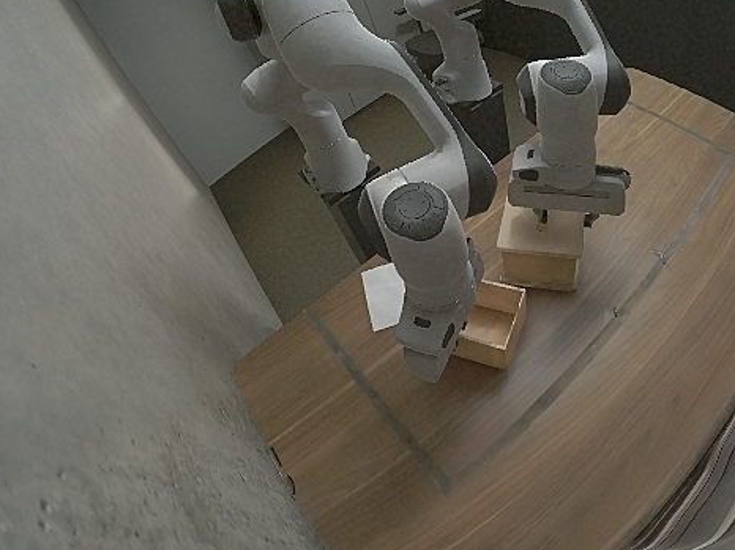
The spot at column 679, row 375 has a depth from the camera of 52 centimeters.
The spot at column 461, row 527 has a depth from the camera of 52 centimeters.
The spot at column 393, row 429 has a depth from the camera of 66 centimeters.
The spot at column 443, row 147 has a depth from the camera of 48 centimeters.
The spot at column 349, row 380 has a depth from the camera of 74 centimeters.
